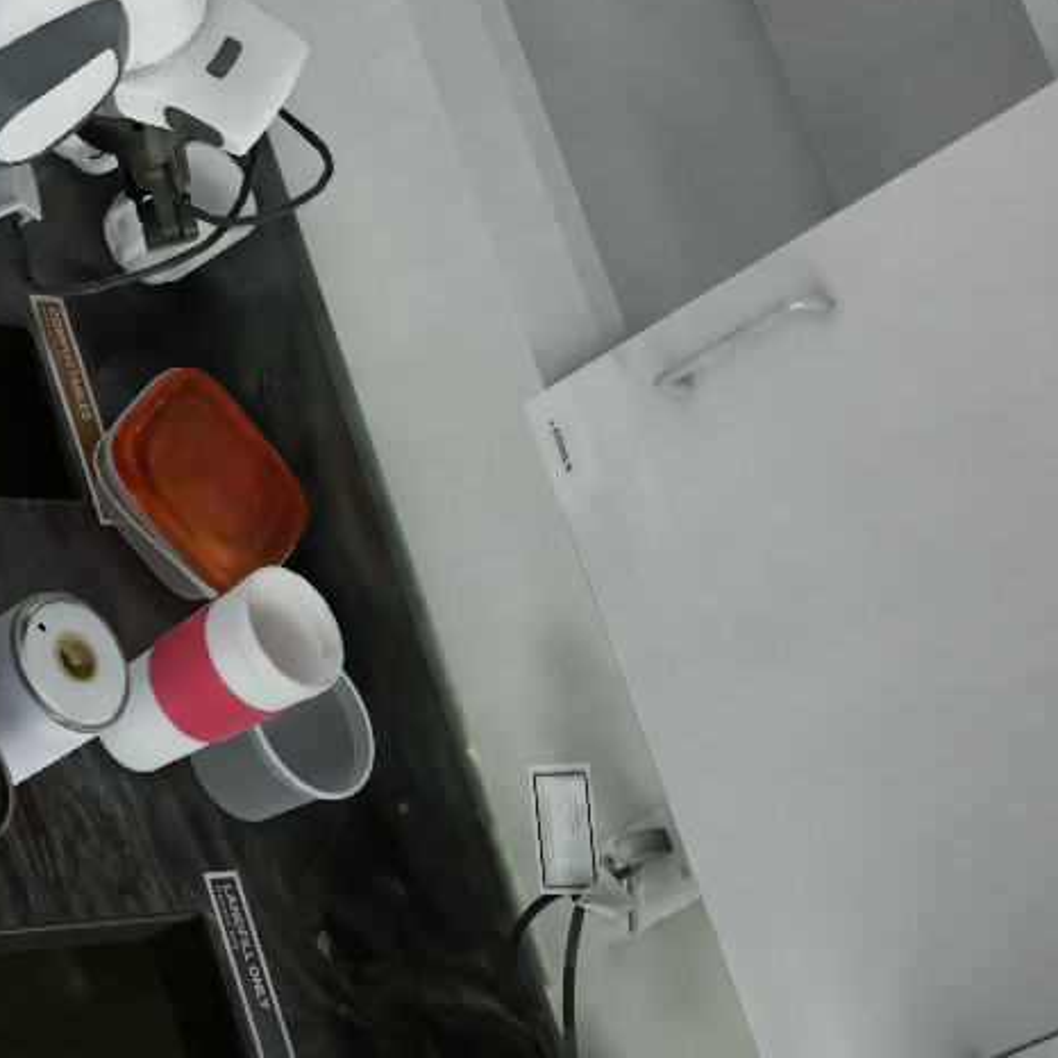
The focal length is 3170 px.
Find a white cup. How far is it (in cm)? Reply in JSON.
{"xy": [262, 673], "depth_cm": 199.4}
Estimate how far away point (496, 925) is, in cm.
216.4
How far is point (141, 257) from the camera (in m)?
2.32
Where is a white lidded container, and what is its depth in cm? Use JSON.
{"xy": [17, 700], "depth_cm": 187.2}
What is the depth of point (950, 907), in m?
1.59
